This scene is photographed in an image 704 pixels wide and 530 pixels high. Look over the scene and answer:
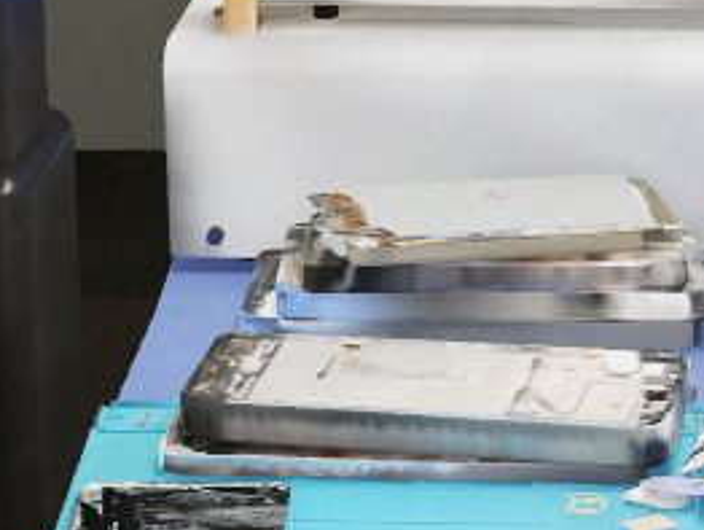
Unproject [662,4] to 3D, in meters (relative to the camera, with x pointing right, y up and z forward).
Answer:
(0.119, 0.100, 1.978)

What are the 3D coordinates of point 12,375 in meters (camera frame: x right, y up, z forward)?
(-0.155, -0.050, 2.359)

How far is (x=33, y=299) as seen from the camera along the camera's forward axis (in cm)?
235.8

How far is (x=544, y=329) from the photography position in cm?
191.7

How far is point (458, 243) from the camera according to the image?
190.4 cm

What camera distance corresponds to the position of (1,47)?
2.326 metres

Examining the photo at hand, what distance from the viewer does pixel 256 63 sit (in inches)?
78.18

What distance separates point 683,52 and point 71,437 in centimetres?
56.9

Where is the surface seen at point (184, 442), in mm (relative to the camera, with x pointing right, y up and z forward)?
(-59, -62, 1808)

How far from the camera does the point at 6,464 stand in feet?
7.783

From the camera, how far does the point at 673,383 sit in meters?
1.812

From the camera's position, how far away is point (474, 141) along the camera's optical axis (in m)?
1.983

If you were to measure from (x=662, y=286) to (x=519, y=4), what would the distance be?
0.471ft

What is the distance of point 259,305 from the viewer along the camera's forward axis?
193.9 cm
